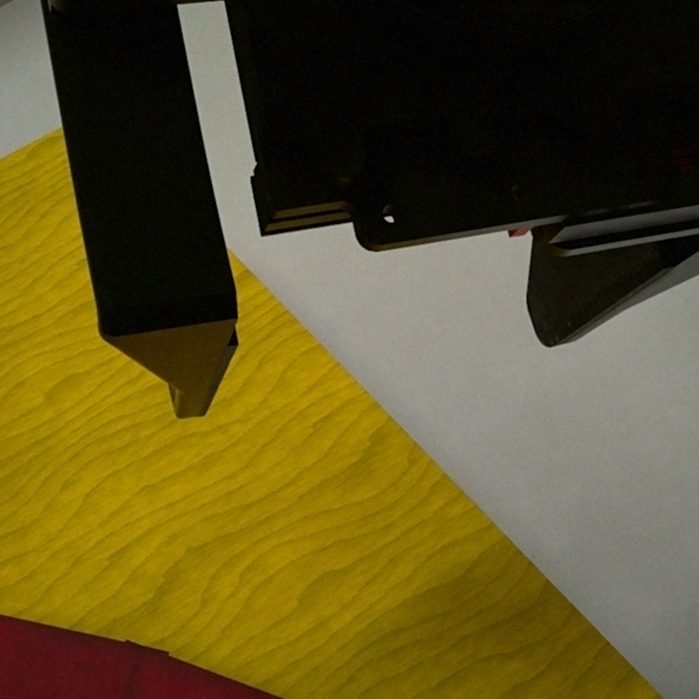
Query: Along the viewing direction, how far away is the surface at x=258, y=261?
a) 1085 mm
b) 567 mm
Result: b
Query: Looking at this photo, what's the depth of the surface at x=63, y=205?
a) 472 mm
b) 900 mm
Result: a
Query: What's the distance from my viewpoint to the surface at x=325, y=79?
a) 443 mm
b) 96 mm
c) 206 mm
Result: c
Query: How far is the surface at x=258, y=261 away from the surface at x=630, y=633?
a) 75 mm
b) 217 mm
c) 127 mm
d) 371 mm
Result: b
Query: Okay, the surface at x=386, y=671 versus the surface at x=630, y=633: which one's closer to the camera?
a) the surface at x=630, y=633
b) the surface at x=386, y=671
Result: b
Query: what is distance of the surface at x=396, y=400 to the camera
a) 763 mm
b) 505 mm
Result: b
Query: How much distance lies between the surface at x=63, y=205 and the surface at x=344, y=309, point to point?
a) 118 mm
b) 57 mm
Result: a
